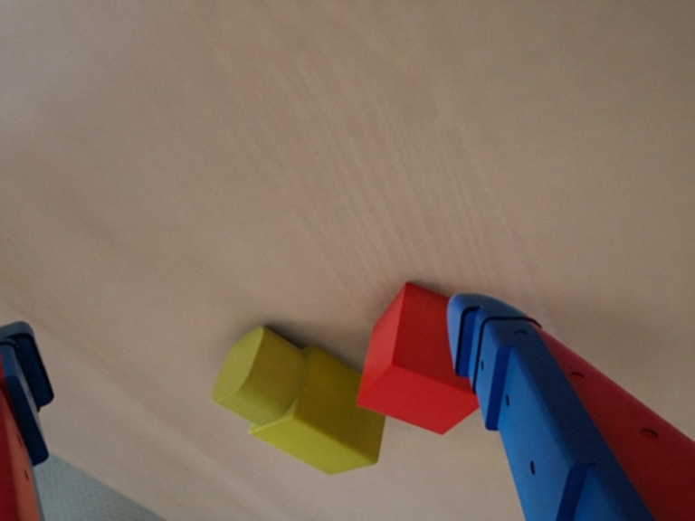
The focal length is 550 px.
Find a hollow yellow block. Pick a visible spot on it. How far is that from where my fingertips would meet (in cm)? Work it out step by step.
Where the fingertips would meet: pixel (365, 308), depth ≈ 8.9 cm
Hollow yellow block: pixel (304, 397), depth ≈ 19.6 cm
Forward = object depth - fingertip depth = 19.6 - 8.9 = 10.7 cm
Right of the fingertips ≈ -1.8 cm
Down from the fingertips ≈ 4.1 cm
Straight-line distance = sqrt(forward^2 + right^2 + down^2) = sqrt(10.7^2 + (-1.8)^2 + 4.1^2) = 11.6 cm
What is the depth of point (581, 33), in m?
0.106
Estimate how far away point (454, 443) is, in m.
0.251
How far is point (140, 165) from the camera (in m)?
0.159
